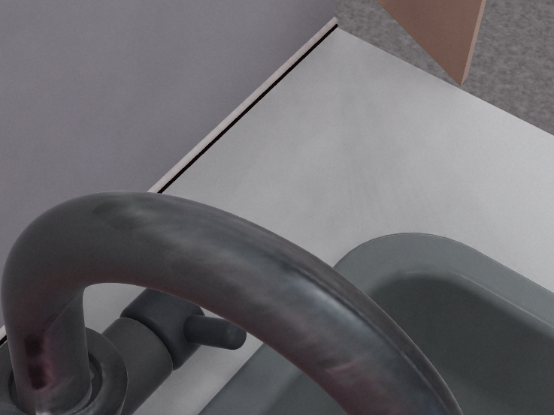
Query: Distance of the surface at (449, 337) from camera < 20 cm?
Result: no
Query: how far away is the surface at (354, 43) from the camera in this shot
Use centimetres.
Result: I'd say 49.2 cm.
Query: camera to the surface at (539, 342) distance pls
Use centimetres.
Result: It's roughly 39.8 cm from the lens.
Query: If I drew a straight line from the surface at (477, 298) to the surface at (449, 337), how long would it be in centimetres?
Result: About 2.6 cm apart.
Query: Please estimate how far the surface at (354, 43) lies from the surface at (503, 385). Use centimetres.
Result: They're about 16.2 cm apart.
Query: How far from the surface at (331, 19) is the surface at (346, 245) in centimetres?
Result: Best guess: 12.4 cm.
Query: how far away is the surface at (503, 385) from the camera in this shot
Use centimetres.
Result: Maybe 42.1 cm.
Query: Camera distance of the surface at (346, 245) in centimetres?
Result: I'd estimate 41.6 cm.
